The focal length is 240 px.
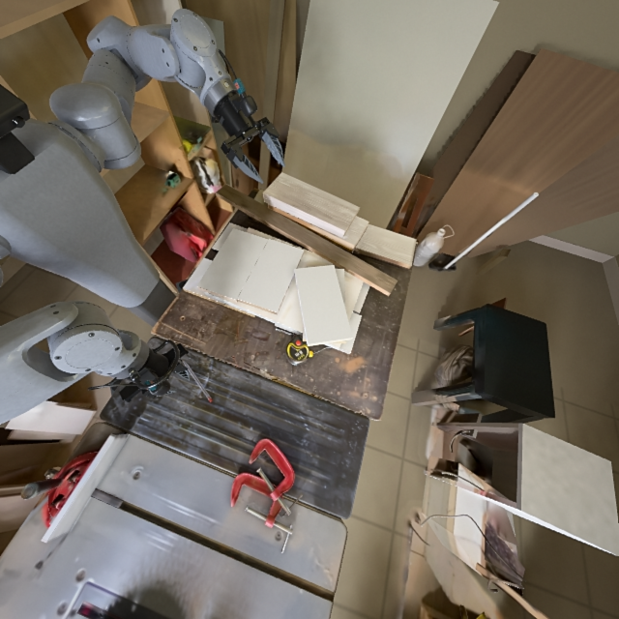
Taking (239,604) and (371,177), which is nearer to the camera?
(239,604)

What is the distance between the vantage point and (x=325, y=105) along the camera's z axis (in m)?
1.30

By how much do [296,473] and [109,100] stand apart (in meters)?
0.89

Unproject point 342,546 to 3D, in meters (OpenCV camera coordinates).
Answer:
(0.074, 0.525, 0.533)

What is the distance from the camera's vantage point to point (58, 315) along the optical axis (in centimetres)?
32.4

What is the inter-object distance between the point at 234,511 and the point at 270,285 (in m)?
0.56

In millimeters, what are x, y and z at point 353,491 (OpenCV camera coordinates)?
(106, 437, 578)

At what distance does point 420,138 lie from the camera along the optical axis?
48.55 inches

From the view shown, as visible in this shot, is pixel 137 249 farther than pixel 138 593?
Yes

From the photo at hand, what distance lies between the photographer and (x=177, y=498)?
542 millimetres

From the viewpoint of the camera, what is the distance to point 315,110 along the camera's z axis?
1.34m

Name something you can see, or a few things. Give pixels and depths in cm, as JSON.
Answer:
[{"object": "wooden board", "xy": [299, 192], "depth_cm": 82.5}, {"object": "brown edged white panel", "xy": [281, 261], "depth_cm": 76.8}, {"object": "long wooden strip", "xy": [233, 196], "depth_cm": 86.7}]

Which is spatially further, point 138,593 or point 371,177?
point 371,177

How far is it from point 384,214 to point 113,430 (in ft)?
5.51

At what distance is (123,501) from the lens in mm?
535

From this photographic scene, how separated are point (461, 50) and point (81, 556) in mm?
1949

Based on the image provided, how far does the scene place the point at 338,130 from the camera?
1362 mm

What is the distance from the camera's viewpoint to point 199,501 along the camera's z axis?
54.4 centimetres
